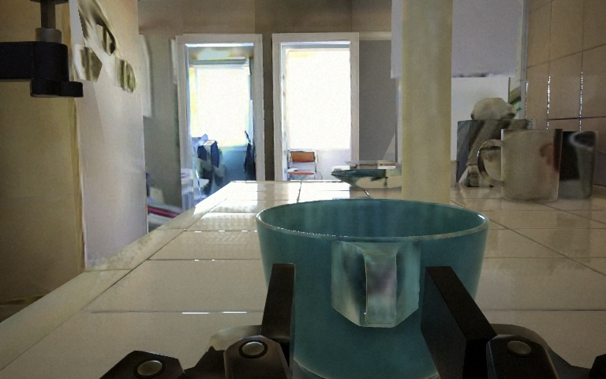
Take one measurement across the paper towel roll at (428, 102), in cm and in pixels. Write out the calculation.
True size ≈ 5.7 cm
Edges: (401, 102), (451, 102)
Size in pixels = 451 − 401 = 50 px
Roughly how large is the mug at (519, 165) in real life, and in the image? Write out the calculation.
True size ≈ 10.3 cm
Edges: (519, 128), (519, 200)
Size in pixels = 200 − 128 = 72 px
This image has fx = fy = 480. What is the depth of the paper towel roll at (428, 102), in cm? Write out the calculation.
Depth = focal length × true size / size in pixels = 480 × 5.7 / 50 = 54.7 cm
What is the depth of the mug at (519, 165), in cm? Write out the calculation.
Depth = focal length × true size / size in pixels = 480 × 10.3 / 72 = 68.7 cm
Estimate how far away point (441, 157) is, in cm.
55.6
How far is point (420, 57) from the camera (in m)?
0.544
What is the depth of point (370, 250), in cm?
14.7
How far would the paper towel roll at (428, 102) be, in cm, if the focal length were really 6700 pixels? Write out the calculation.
Depth = focal length × true size / size in pixels = 6700 × 5.7 / 50 = 763.8 cm
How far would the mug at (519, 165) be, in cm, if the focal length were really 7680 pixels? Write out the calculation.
Depth = focal length × true size / size in pixels = 7680 × 10.3 / 72 = 1098.7 cm
